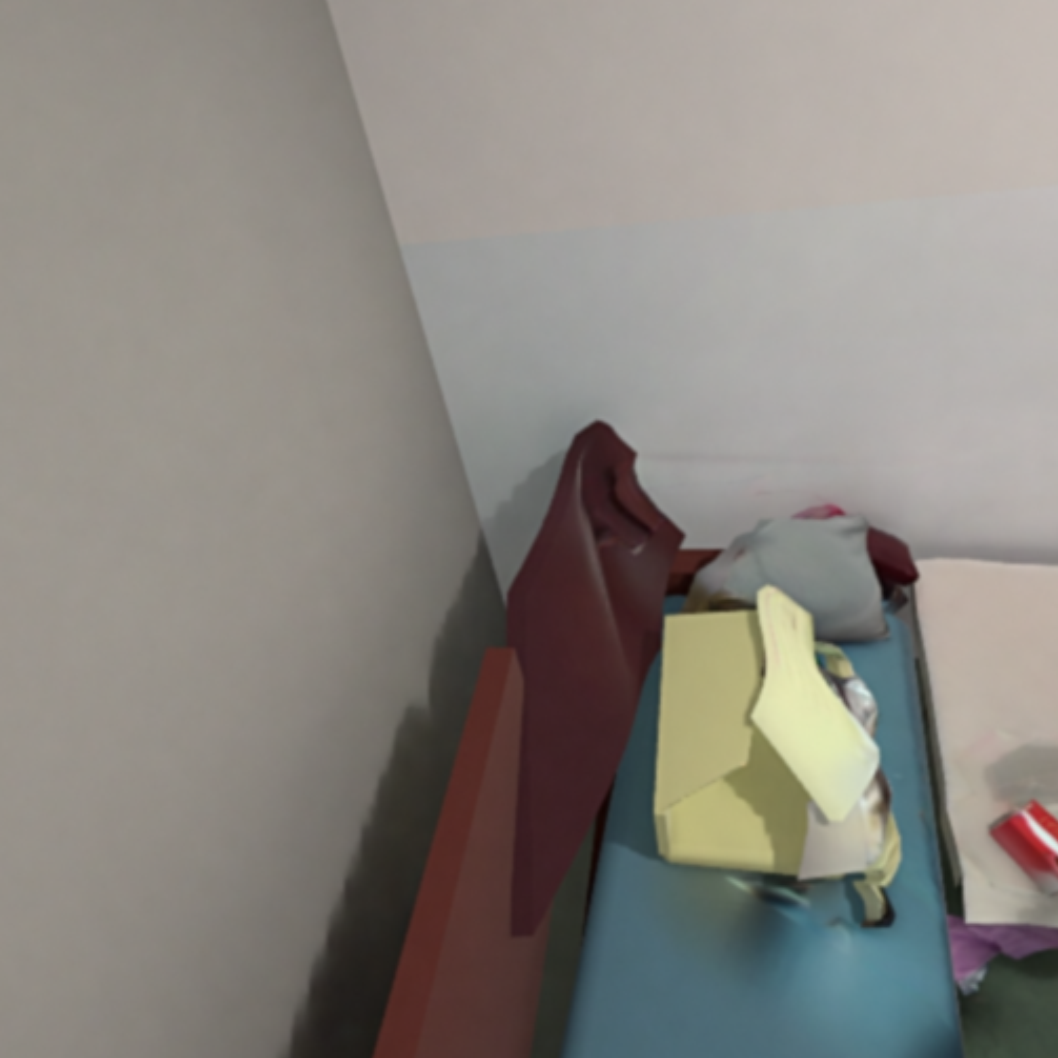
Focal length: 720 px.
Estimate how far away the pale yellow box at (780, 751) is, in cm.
137.5
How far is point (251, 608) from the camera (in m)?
1.108
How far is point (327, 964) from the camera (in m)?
1.311
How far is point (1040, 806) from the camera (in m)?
1.317
